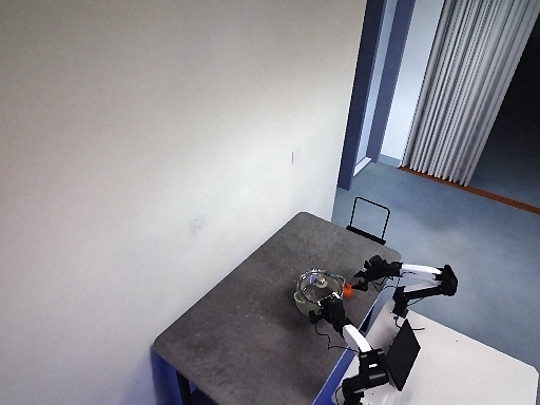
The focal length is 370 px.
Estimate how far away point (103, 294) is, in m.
1.400
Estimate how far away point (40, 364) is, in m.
1.277
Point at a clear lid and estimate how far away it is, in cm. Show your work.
Position in the image: (313, 286)
Opposite edges: (298, 289), (340, 280)
Apparent size = √((340 − 298)² + (289 − 280)²) = 43 px
True size ≈ 23.2 cm
Depth = focal length × true size ÷ apparent size = 370 × 23.2 ÷ 43 = 199.6 cm
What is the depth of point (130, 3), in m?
1.070
